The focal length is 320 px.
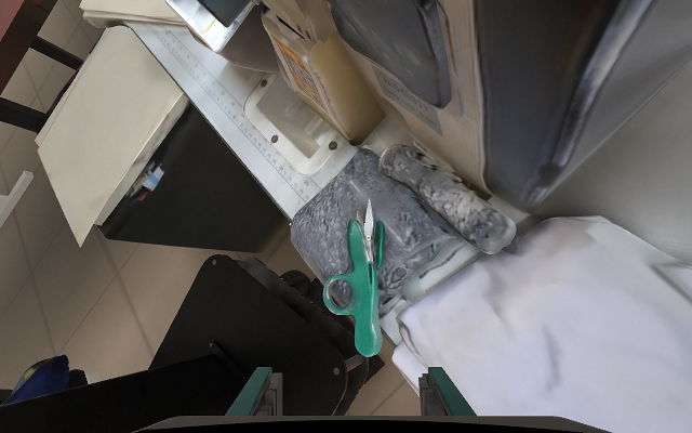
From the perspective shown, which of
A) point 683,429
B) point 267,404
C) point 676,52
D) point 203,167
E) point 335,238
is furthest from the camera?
point 203,167

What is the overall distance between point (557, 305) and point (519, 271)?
0.094 ft

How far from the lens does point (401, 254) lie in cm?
24.6

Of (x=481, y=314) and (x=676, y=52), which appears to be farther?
(x=481, y=314)

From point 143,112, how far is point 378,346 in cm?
69.2

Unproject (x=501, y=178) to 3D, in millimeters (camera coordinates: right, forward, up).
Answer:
(87, 181, 22)

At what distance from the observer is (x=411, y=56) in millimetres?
132

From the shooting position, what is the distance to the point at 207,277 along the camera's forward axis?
0.797 metres

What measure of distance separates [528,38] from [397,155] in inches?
6.49

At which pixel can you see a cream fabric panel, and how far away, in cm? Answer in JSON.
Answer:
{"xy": [130, 83], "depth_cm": 70.8}

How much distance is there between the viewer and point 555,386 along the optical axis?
195 mm

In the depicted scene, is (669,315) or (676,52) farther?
(669,315)

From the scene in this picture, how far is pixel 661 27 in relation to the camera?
7.3cm

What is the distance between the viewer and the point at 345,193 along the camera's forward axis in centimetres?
27.8

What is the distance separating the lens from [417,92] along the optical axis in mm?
152

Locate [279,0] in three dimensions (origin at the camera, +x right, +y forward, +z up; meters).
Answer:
(-0.040, 0.194, 0.129)

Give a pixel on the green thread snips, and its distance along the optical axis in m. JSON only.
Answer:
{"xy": [358, 253], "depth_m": 0.252}

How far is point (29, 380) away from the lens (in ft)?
2.419

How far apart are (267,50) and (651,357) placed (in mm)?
347
